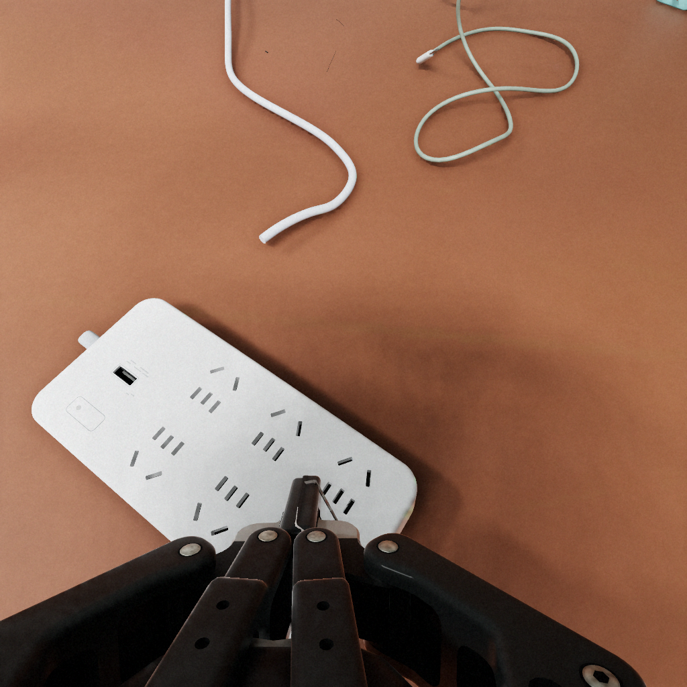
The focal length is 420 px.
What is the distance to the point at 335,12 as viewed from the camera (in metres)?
0.449

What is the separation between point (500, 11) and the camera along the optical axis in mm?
448

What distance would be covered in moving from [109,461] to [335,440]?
107mm

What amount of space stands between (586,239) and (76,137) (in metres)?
0.410

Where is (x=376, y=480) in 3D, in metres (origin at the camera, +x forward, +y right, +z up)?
(0.197, 0.015, -0.064)

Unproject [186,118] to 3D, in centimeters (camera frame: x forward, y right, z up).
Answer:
(36.4, -13.6, 19.4)

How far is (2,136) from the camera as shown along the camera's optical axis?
354 mm

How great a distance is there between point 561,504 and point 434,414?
0.250 ft

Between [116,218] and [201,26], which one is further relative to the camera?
[201,26]

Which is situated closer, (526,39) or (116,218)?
(116,218)

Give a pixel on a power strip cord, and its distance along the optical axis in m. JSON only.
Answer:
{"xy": [352, 176], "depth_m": 0.319}

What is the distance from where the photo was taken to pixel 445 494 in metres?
0.216

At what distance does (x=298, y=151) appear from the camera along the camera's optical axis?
343 millimetres

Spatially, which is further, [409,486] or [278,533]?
[409,486]

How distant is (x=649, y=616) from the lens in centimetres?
19.1

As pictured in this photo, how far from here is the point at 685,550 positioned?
8.01 inches

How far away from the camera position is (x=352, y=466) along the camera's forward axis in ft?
0.653

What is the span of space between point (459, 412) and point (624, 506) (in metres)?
0.091
